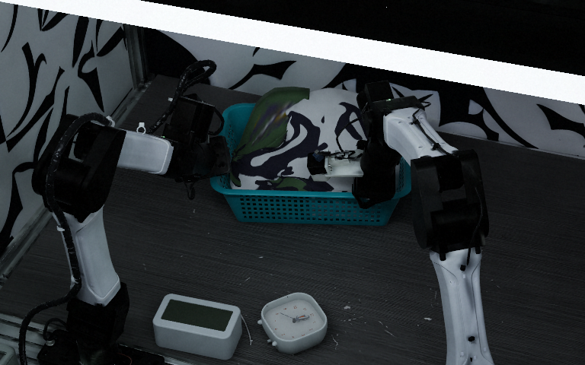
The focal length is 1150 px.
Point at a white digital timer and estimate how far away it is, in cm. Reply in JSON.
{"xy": [223, 328], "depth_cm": 184.5}
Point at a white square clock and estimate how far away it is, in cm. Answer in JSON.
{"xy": [282, 322], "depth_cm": 187.1}
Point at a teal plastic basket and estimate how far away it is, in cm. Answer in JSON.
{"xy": [231, 198], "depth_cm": 205.1}
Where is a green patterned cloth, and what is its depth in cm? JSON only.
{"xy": [261, 130], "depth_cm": 214.7}
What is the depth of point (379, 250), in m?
2.050
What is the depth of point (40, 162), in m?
1.616
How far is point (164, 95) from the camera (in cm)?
241.4
